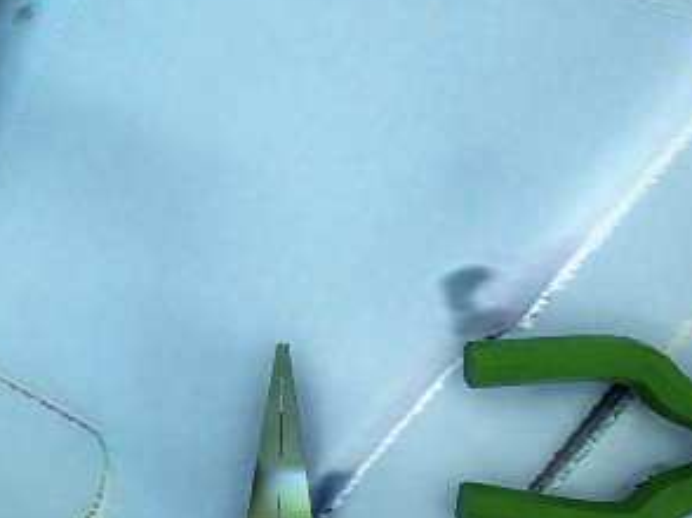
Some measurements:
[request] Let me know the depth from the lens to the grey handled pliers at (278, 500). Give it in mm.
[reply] 101 millimeters.
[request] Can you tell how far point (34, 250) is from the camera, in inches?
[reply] I'd estimate 4.4 inches.
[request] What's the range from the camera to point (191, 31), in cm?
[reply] About 12.0 centimeters from the camera.
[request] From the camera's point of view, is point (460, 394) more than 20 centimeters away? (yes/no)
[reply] No
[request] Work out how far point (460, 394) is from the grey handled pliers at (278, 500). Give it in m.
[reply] 0.042 meters
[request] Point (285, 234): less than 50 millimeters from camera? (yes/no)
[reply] No
